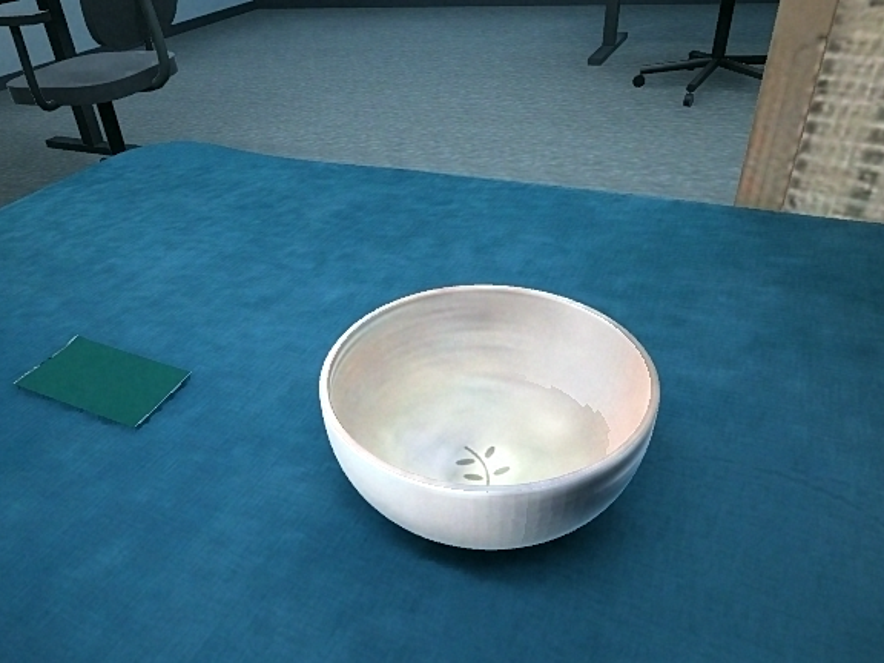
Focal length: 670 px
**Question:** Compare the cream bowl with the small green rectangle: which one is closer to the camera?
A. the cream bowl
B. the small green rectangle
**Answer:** A. the cream bowl

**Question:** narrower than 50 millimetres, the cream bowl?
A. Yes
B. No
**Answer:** B. No

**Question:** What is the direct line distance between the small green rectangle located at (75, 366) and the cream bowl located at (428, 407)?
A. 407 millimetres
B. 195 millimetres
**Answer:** B. 195 millimetres

